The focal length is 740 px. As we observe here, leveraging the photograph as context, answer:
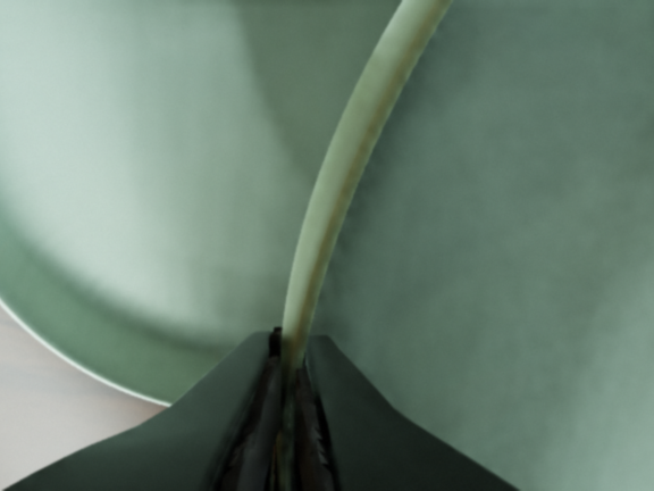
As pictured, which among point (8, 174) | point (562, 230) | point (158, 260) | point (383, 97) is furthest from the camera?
point (158, 260)

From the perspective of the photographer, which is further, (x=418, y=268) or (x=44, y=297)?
(x=44, y=297)

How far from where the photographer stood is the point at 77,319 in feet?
0.574

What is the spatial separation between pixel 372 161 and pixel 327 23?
9.5 centimetres

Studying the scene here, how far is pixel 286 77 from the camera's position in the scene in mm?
181

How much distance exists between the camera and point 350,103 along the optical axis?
0.082 metres

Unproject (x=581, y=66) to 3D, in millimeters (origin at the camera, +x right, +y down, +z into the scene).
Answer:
(35, -25, 103)

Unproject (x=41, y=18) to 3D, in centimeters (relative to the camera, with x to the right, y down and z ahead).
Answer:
(-6.0, -4.8, 15.3)

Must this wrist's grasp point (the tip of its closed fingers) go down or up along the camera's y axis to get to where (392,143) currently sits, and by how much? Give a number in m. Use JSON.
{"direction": "up", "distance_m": 0.030}

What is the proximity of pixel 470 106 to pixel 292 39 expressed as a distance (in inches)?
3.53

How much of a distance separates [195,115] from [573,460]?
0.112 metres

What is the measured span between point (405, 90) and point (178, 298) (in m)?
0.118

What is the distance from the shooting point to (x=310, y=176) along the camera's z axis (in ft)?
0.641

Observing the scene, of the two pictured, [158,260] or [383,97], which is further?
[158,260]

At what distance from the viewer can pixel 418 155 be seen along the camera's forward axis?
98 mm

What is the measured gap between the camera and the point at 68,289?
177 mm

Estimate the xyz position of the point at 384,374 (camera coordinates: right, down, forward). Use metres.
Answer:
(0.009, 0.020, 0.113)

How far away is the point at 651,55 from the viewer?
10.8 centimetres

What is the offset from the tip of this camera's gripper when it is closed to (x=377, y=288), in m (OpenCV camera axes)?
(0.012, -0.011, 0.004)

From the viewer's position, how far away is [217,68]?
17.3 cm

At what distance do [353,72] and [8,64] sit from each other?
8.2 cm

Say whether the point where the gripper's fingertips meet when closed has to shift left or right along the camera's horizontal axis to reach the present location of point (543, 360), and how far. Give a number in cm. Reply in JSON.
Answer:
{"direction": "right", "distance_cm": 4.2}

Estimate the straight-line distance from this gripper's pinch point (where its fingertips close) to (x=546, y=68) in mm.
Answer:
54

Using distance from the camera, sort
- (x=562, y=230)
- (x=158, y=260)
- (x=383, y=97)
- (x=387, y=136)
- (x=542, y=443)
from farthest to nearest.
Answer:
1. (x=158, y=260)
2. (x=542, y=443)
3. (x=562, y=230)
4. (x=387, y=136)
5. (x=383, y=97)

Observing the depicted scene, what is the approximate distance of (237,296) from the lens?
20.2 cm

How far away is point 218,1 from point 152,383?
9.3cm

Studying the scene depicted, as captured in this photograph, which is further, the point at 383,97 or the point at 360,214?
the point at 360,214
